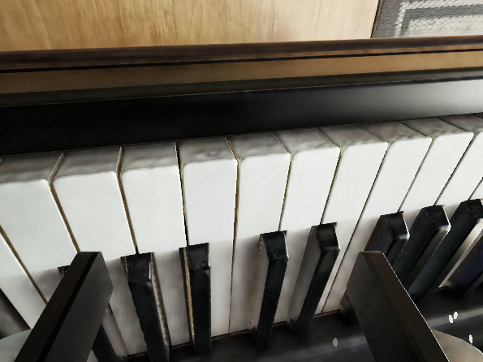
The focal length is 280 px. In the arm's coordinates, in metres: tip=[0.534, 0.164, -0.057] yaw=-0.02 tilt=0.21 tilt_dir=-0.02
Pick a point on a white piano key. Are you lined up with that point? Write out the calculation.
White piano key: pixel (442, 157)
Where the gripper would land: (219, 206)
Error right in the image ~ 0.114 m
Error up in the image ~ 0.012 m
Image right, in the arm's axes = (cos(yaw), sin(yaw)) = (cos(-0.02), sin(-0.02)) = (1.000, -0.020)
Image up, in the arm's axes = (-sin(yaw), cos(yaw)) = (0.020, 1.000)
Move = error right * image right + error up * image up = 0.114 * (1.000, -0.020) + 0.012 * (0.020, 1.000) = (0.114, 0.010) m
Target = tip + move = (0.534, 0.164) + (0.114, 0.010) = (0.648, 0.174) m
Length of the move = sqrt(0.114**2 + 0.010**2) = 0.114 m
Lined up (within 0.02 m)? 0.114 >= 0.02, so no
